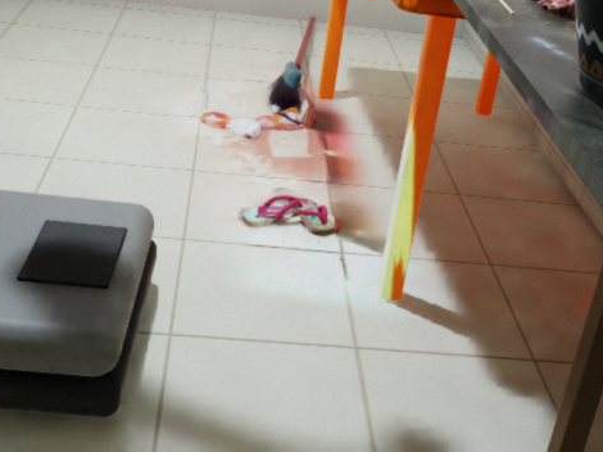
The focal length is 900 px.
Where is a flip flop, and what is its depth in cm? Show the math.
Pixel: (272, 213)
Edges: (242, 214), (316, 204)
Size in the image = √((316 − 242)² + (214 − 204)²) = 75 px
True size ≈ 18.9 cm
Depth = focal length × true size ÷ size in the image = 900 × 18.9 ÷ 75 = 226.8 cm
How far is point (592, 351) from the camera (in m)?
1.32
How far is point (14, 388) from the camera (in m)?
1.39
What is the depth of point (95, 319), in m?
1.41
